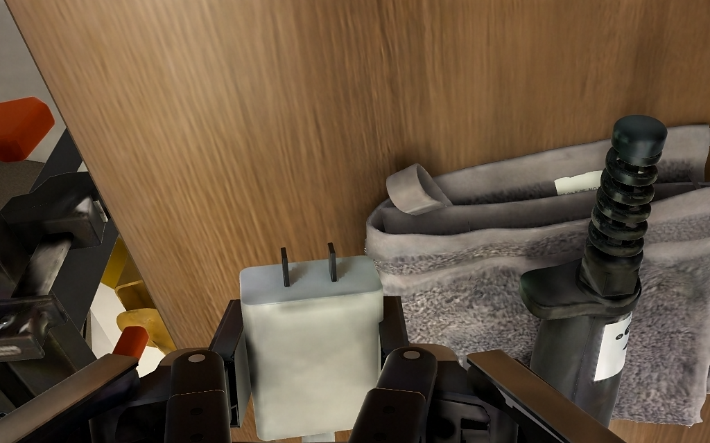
closest between point column 444, row 407 and the white charger located at column 300, row 359: point column 444, row 407
closest between point column 57, row 342 and point column 666, row 154: point column 666, row 154
distance the white charger located at column 300, row 359 to point column 390, row 254 (inches): 5.5
depth reading for point column 387, row 167 (inches): 12.5
